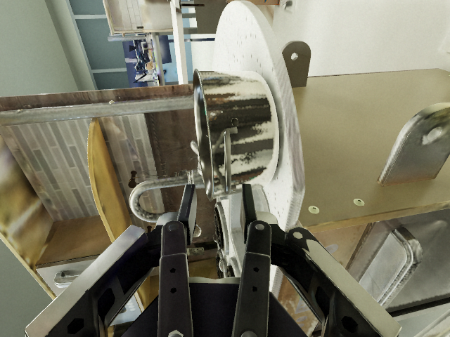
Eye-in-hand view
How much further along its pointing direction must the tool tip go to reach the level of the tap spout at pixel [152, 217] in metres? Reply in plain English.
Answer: 0.238m ahead.
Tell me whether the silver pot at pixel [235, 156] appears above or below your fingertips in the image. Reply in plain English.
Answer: The silver pot at pixel [235, 156] appears above the fingertips in the image.
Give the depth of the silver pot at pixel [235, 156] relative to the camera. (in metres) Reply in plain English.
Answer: Maybe 0.199m.
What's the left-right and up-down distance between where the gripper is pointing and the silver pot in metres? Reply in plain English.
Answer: Slide 0.013m right and 0.013m up.
